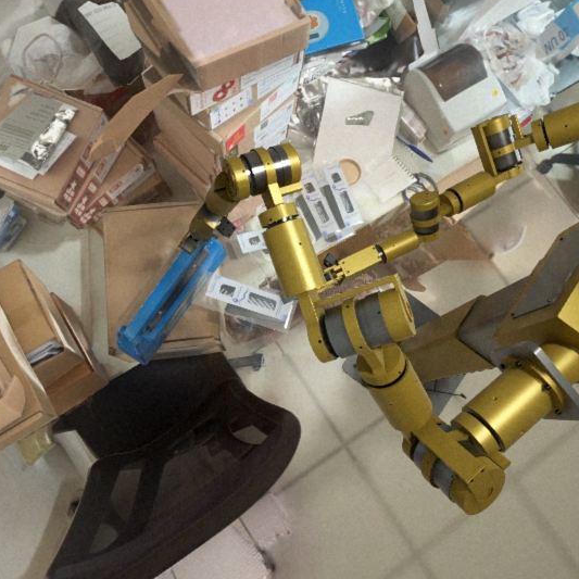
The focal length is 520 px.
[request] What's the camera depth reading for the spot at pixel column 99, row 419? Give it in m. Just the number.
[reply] 1.57
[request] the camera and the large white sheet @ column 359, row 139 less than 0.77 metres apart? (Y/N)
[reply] N
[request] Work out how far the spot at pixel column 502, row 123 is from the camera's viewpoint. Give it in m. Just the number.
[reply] 1.21
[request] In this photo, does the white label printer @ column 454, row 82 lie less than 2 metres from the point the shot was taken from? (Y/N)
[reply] Y
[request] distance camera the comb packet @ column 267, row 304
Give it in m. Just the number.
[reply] 1.15
